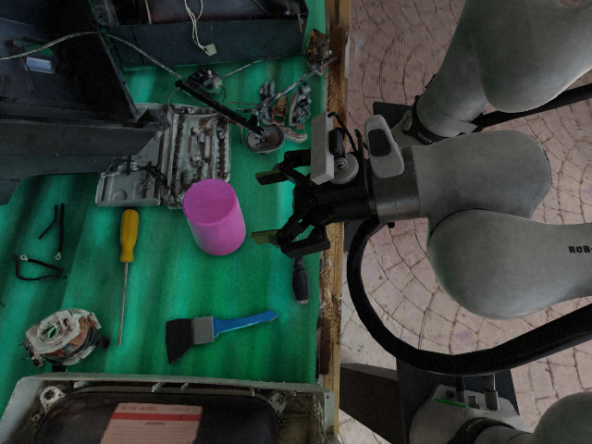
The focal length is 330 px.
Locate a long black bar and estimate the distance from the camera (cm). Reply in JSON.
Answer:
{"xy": [197, 94], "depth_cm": 72.8}

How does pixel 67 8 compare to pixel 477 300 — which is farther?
pixel 67 8

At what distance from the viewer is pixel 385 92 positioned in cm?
189.8

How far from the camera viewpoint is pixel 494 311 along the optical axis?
0.892 ft

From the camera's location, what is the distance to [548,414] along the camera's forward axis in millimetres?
325

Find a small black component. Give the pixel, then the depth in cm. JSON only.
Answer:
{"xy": [214, 81], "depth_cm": 76.0}

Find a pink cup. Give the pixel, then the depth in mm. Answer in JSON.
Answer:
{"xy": [208, 195], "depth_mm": 552}

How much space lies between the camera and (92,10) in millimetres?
644

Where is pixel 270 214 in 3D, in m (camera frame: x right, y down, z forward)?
(-0.055, -0.017, 0.707)

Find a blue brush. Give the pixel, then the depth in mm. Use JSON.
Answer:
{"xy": [183, 331], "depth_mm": 590}

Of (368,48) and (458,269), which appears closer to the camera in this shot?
(458,269)

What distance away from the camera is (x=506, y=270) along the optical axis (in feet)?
0.85

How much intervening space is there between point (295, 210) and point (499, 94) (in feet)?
1.08

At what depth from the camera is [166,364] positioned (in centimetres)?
57.7

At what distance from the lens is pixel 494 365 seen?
11.82 inches

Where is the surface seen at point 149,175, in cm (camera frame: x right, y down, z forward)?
(-30.2, -9.6, 66.9)

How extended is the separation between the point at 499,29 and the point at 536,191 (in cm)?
26.6

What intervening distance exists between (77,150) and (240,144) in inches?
13.54

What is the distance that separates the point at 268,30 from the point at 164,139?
1.157 ft

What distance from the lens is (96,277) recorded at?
23.94 inches

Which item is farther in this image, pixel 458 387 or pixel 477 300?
pixel 458 387
